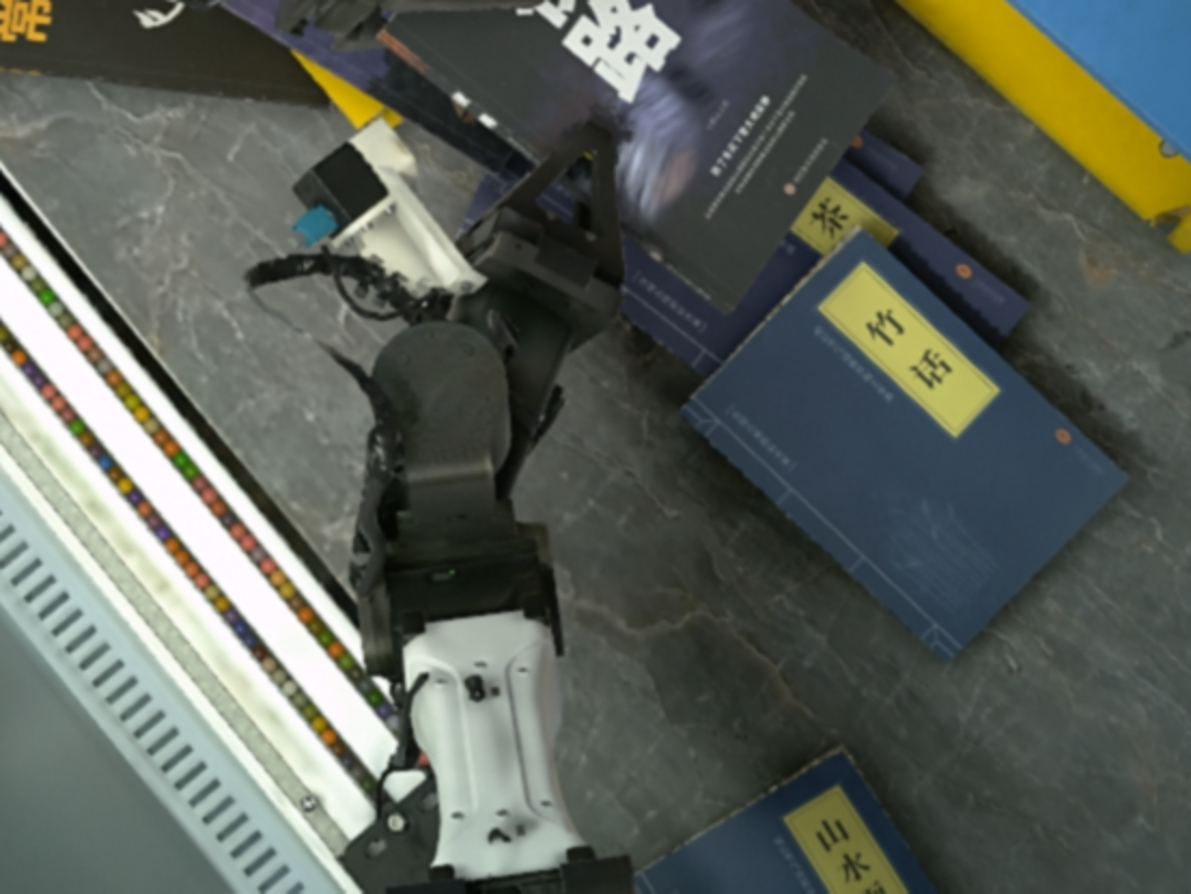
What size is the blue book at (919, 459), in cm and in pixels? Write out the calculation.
Actual size ≈ 18.4 cm
Opposite edges: (766, 316), (1037, 570)
Size in the image = sqrt((1037 - 766)^2 + (570 - 316)^2) = 371 px
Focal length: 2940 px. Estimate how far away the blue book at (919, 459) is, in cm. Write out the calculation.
Distance from the camera = focal length * actual size / size in the image = 2940 * 18.4 / 371 = 145.8 cm
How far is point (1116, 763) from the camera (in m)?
1.471
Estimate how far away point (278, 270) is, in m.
1.304
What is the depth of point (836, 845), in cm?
144.1
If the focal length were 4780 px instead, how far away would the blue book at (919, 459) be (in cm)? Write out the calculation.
Distance from the camera = focal length * actual size / size in the image = 4780 * 18.4 / 371 = 237.1 cm
